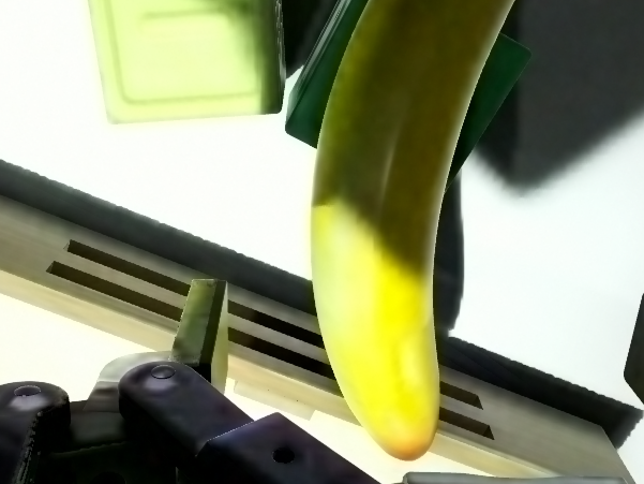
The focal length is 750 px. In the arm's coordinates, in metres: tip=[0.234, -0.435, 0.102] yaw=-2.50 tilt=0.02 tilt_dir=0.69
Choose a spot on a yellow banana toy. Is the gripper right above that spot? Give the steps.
Yellow banana toy: at (425, 92)
Where the gripper would land: (402, 245)
Error right in the image ≈ 0.001 m
Error up in the image ≈ 0.040 m
Image right, in the arm's axes = (cos(yaw), sin(yaw)) = (cos(-2.50), sin(-2.50)) = (-0.801, -0.598)
Image up, in the arm's axes = (-sin(yaw), cos(yaw)) = (0.598, -0.801)
Move = error right * image right + error up * image up = 0.001 * (-0.801, -0.598) + 0.040 * (0.598, -0.801) = (0.023, -0.033) m
Goal = tip + move = (0.234, -0.435) + (0.023, -0.033) = (0.257, -0.468) m
Length of the move = sqrt(0.023^2 + (-0.033)^2) = 0.040 m
Lined up (within 0.02 m)? 0.040 >= 0.02, so no
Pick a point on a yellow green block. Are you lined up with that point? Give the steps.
Yellow green block: at (210, 12)
Where the gripper would land: (402, 245)
Error right in the image ≈ -0.055 m
Error up in the image ≈ 0.055 m
Image right, in the arm's axes = (cos(yaw), sin(yaw)) = (cos(-2.50), sin(-2.50)) = (-0.801, -0.598)
Image up, in the arm's axes = (-sin(yaw), cos(yaw)) = (0.598, -0.801)
Move = error right * image right + error up * image up = -0.055 * (-0.801, -0.598) + 0.055 * (0.598, -0.801) = (0.077, -0.011) m
Goal = tip + move = (0.234, -0.435) + (0.077, -0.011) = (0.311, -0.446) m
Length of the move = sqrt(0.077^2 + (-0.011)^2) = 0.078 m
Lined up (within 0.02 m)? 0.078 >= 0.02, so no
